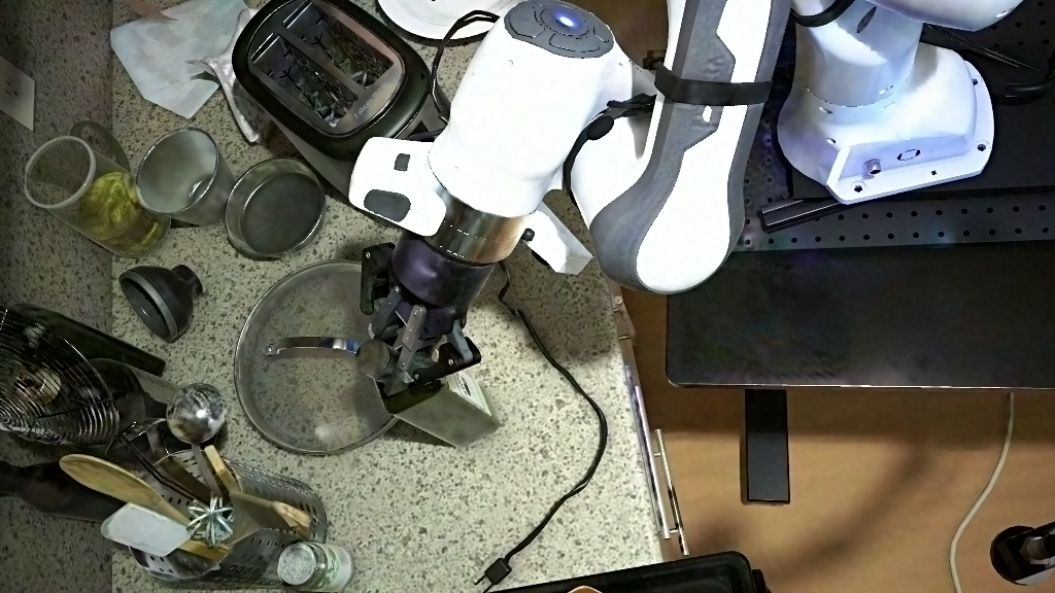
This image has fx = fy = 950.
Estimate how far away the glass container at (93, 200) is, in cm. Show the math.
True size ≈ 17.0 cm
Edge pixels: (51, 139), (133, 257)
Apparent size = √((133 - 51)² + (257 - 139)²) = 144 px
Distance from the camera = focal length × true size / apparent size = 950 × 17.0 / 144 = 112.2 cm
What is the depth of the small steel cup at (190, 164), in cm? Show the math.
True size ≈ 11.2 cm
Edge pixels: (172, 218), (202, 129)
Apparent size = √((202 - 172)² + (218 - 129)²) = 94 px
Distance from the camera = focal length × true size / apparent size = 950 × 11.2 / 94 = 113.2 cm
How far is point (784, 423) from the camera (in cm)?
172.3
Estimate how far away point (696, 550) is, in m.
1.77
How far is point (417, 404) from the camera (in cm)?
83.9
